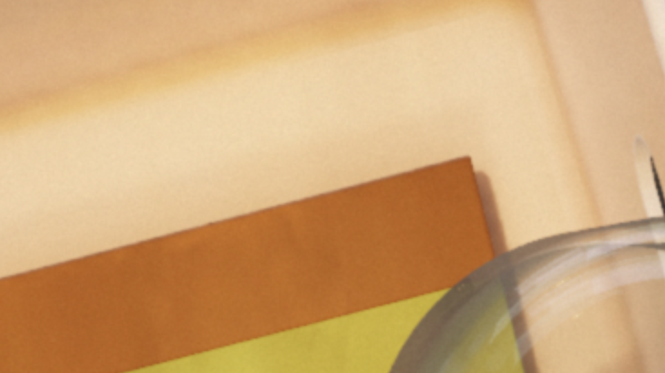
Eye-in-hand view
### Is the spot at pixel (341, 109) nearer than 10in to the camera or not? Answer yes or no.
No

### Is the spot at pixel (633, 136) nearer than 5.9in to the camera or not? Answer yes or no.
No

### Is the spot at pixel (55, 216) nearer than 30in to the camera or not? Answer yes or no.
Yes

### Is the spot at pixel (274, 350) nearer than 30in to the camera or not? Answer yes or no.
Yes

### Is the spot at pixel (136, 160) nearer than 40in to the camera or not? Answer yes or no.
Yes

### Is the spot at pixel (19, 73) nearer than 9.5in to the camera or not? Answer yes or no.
No

